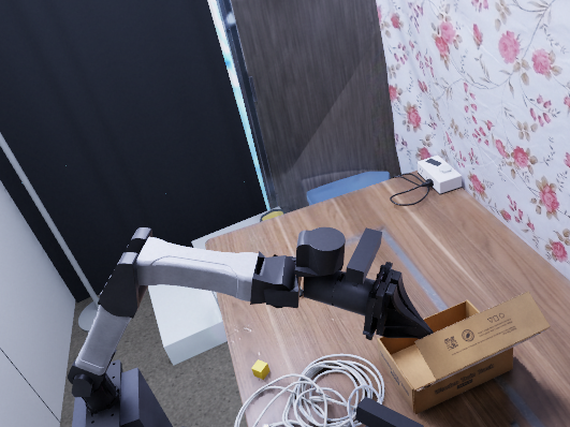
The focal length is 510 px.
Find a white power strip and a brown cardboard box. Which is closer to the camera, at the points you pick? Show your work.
White power strip: at (446, 178), depth: about 142.0 cm
Brown cardboard box: at (459, 347), depth: about 76.8 cm
Comparison: 76.8 < 142.0
Answer: brown cardboard box
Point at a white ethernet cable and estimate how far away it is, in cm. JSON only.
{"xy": [310, 373], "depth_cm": 102.3}
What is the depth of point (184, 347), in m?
2.253
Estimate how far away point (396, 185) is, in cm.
151.9
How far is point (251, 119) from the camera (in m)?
2.541
